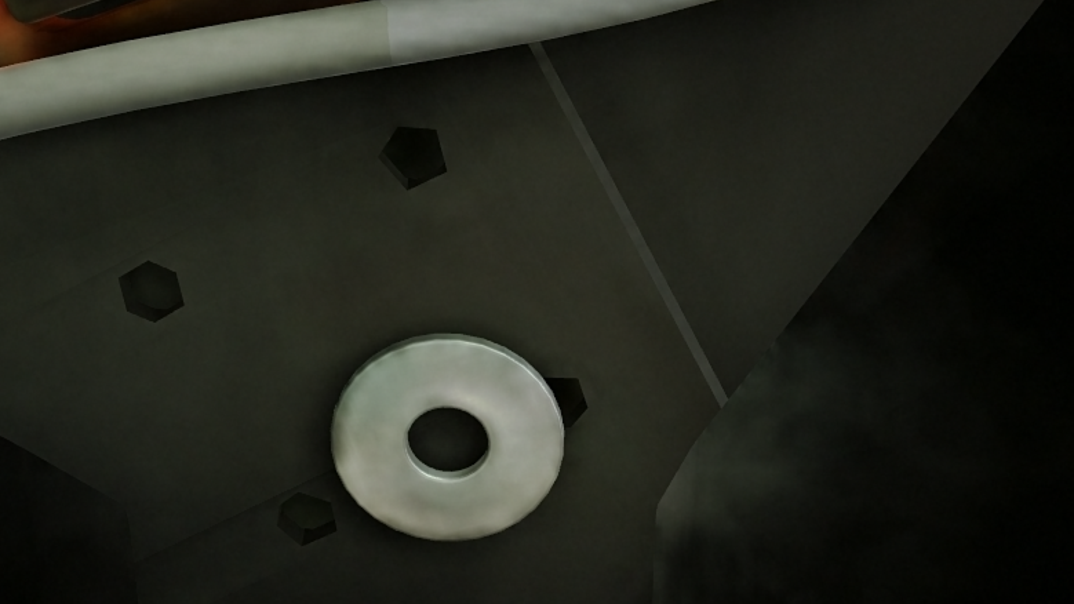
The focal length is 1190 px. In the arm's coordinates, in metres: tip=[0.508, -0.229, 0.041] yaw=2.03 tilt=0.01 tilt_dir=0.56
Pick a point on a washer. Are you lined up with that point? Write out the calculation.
Washer: pixel (516, 397)
Spot straight below the gripper: (423, 398)
Error right in the picture ≈ 0.008 m
Error up in the picture ≈ 0.000 m
Picture right, in the arm's axes = (cos(yaw), sin(yaw)) = (cos(2.03), sin(2.03)) = (-0.443, 0.896)
Picture up, in the arm's axes = (-sin(yaw), cos(yaw)) = (-0.896, -0.443)
Move = error right × picture right + error up × picture up = 0.008 × (-0.443, 0.896) + 0.000 × (-0.896, -0.443) = (-0.004, 0.007) m
Target = tip + move = (0.508, -0.229) + (-0.004, 0.007) = (0.504, -0.222) m
Distance to move = √((-0.004)² + 0.007²) = 0.008 m
Lined up (within 0.02 m)? 0.008 < 0.02, so yes
